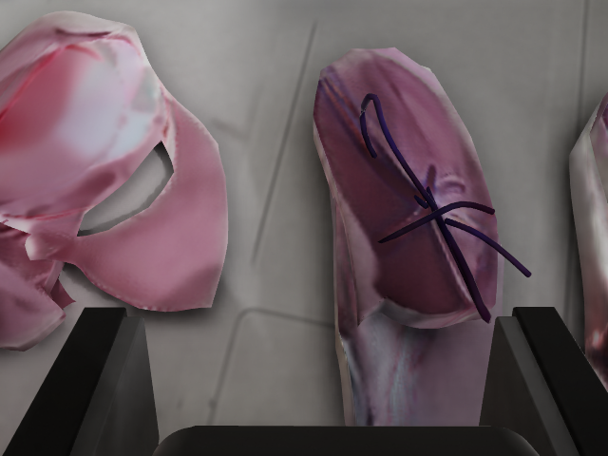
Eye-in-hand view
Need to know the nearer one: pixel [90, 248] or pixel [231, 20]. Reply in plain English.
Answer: The nearer to the camera, of pixel [90, 248] and pixel [231, 20], is pixel [90, 248].
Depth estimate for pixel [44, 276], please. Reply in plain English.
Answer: The camera sees pixel [44, 276] at a depth of 18.4 cm.
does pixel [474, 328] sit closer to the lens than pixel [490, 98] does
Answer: yes
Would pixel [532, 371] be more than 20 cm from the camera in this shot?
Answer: no
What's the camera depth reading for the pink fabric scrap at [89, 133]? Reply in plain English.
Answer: The picture puts the pink fabric scrap at [89, 133] at a depth of 20.7 cm.
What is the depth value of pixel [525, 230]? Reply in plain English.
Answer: In camera coordinates, pixel [525, 230] has a depth of 20.5 cm.
